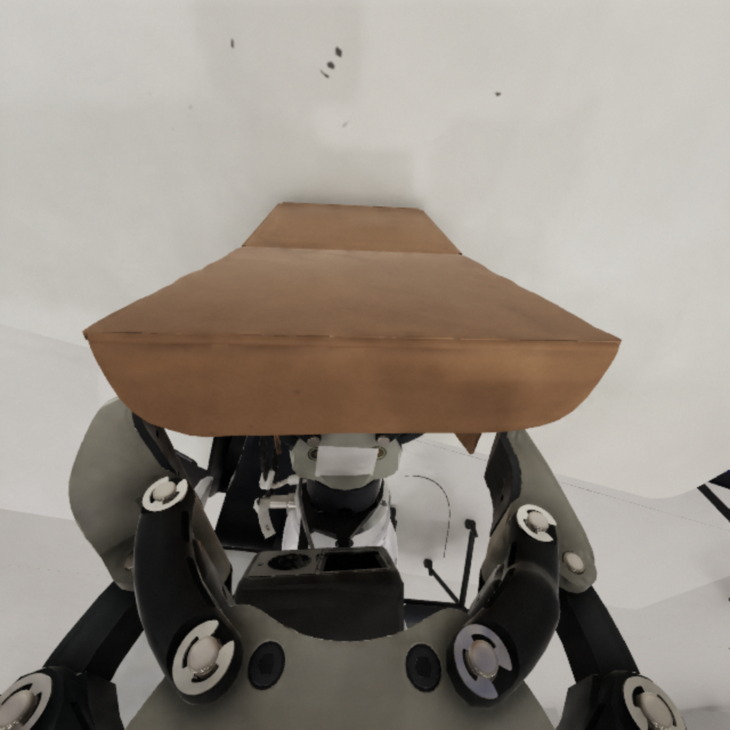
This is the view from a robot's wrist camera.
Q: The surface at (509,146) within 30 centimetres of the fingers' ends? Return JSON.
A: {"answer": true}
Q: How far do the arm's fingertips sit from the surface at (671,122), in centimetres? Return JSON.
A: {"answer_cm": 21.3}
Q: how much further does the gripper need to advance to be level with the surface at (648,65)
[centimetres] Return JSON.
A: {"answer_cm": 10.7}
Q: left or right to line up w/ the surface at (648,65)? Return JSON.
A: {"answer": "right"}
